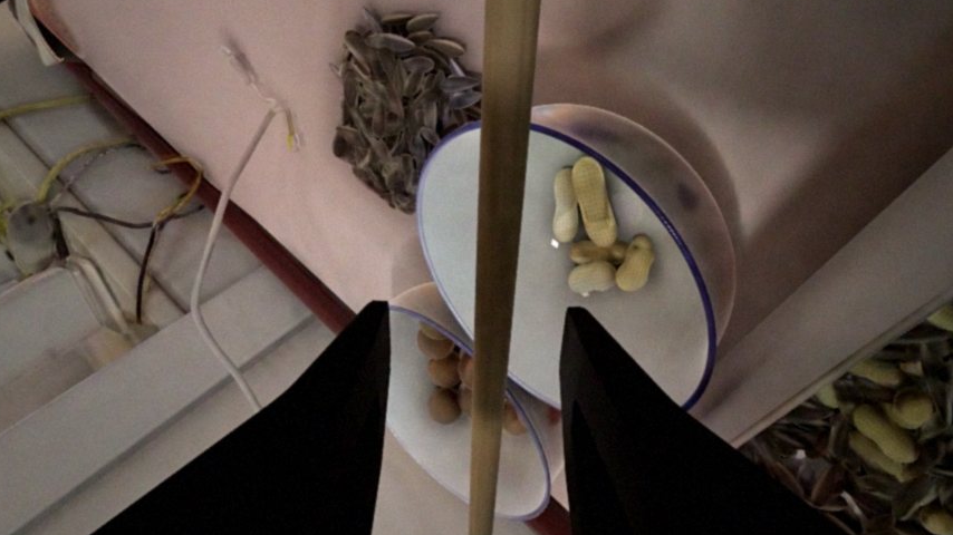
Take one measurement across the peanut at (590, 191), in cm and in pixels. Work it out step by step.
Physical size ≈ 4.3 cm
Edge pixels: (582, 157), (605, 247)
Size in pixels = √((605 - 582)² + (247 - 157)²) = 93 px
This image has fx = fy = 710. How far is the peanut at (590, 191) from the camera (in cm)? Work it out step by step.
Depth = focal length × physical size / size in pixels = 710 × 4.3 / 93 = 32.8 cm
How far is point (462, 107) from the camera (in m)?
0.348
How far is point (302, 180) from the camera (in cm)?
50.0
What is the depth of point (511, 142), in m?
0.104
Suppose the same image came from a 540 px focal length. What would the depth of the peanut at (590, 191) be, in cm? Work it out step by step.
Depth = focal length × physical size / size in pixels = 540 × 4.3 / 93 = 25.0 cm
